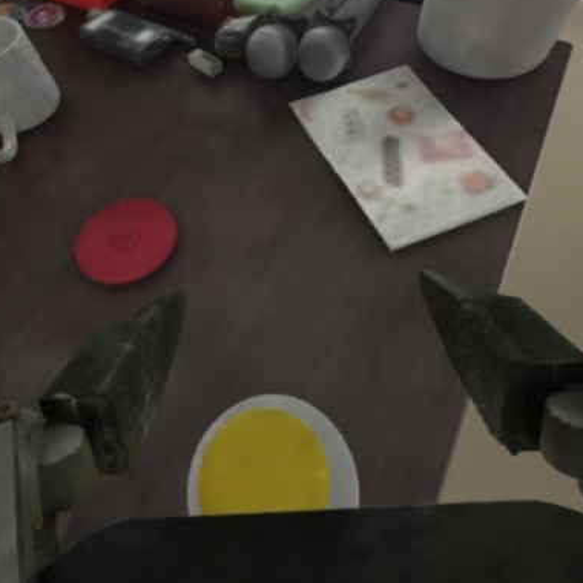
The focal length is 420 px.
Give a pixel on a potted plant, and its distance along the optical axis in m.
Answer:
(484,17), 0.379 m

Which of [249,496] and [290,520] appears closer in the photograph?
[290,520]

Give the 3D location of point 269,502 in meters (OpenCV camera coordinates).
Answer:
(-0.007, 0.058, 0.128)

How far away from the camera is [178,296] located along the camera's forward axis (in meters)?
0.130

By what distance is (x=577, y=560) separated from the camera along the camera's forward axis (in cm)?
4.8

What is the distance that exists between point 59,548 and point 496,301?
9.8cm

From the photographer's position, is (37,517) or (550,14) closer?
(37,517)

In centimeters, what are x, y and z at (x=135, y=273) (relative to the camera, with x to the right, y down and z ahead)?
(-13.1, -1.9, 34.3)

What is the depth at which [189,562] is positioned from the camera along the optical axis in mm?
50

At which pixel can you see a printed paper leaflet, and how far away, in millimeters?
(364, 131), 407 millimeters

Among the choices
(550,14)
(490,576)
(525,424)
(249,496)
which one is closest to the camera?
(490,576)

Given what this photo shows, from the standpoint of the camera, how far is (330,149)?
39.8cm

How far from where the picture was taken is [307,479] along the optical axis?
130 millimetres

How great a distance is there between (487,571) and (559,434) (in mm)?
37

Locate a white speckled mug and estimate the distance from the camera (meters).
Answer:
(19, 102), 0.395 meters

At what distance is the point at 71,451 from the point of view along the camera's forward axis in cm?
7.4

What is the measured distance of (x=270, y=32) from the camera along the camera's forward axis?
1.288 feet

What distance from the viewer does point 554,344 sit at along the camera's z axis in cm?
8.5

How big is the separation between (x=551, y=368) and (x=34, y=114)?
0.510 metres

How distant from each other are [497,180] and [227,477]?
358 mm
